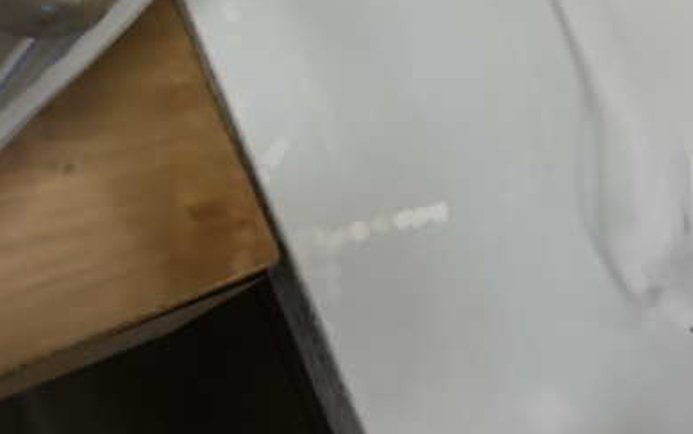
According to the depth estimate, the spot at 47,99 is 25.7 cm from the camera.
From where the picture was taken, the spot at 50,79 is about 25.8 cm away.
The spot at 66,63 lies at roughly 26.1 cm from the camera.
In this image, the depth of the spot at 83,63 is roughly 26.3 cm.
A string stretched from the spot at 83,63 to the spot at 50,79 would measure 1.0 cm.
